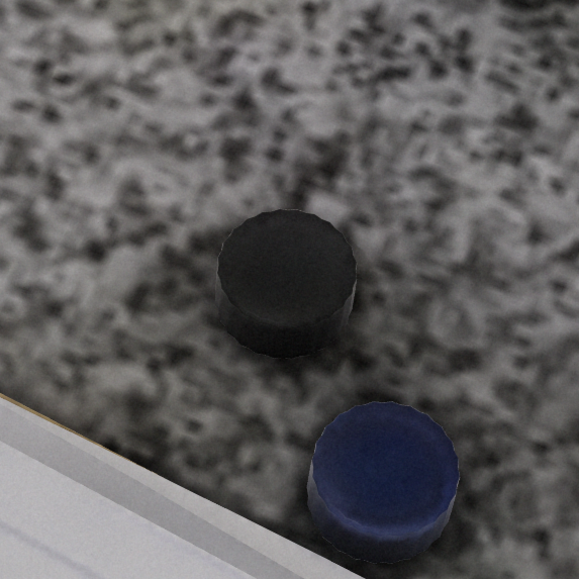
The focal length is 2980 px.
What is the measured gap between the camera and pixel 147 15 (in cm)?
57.5

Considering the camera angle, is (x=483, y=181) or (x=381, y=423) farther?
(x=483, y=181)

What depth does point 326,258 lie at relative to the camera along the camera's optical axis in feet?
1.757

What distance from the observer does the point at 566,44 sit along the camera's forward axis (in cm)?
57.8

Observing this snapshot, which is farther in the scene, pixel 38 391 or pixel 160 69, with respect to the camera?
pixel 160 69

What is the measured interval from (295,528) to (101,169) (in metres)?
0.081

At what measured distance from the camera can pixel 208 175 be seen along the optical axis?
0.558m

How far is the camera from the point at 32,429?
52.1 cm

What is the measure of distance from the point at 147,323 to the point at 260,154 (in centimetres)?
4.2

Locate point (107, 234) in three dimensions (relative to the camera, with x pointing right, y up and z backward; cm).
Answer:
(-3.3, 1.0, -55.1)

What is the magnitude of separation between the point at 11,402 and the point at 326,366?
5.8 cm

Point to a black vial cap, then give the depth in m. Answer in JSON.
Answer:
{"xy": [271, 303], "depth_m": 0.530}

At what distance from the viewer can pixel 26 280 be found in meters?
0.545

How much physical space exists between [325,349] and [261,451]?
0.079 ft

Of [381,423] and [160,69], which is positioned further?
[160,69]

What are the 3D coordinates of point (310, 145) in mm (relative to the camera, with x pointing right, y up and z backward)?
(4, 27, -563)

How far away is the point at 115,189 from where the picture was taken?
556 millimetres

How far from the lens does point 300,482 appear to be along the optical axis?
20.81 inches

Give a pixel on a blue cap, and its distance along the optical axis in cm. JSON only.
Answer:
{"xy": [373, 478], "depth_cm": 51.5}
